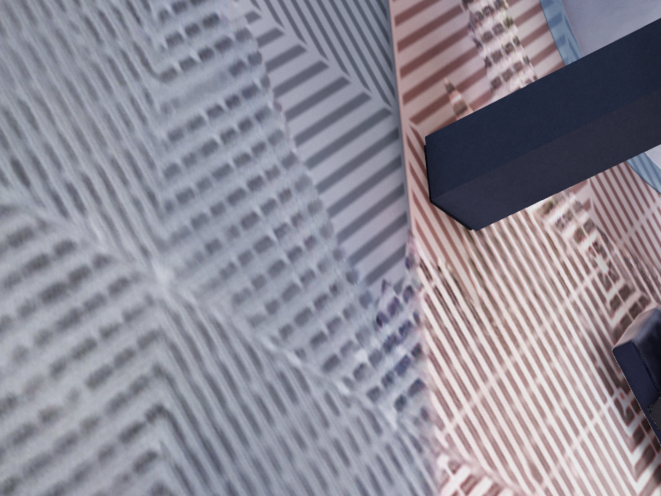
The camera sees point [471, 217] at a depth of 124.6 cm.
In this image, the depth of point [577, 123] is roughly 118.4 cm.
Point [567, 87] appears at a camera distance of 119.9 cm.
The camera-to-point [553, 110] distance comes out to 119.9 cm.
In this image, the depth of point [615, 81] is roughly 118.0 cm.
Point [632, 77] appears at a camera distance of 117.4 cm.
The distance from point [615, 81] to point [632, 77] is 1.0 cm.
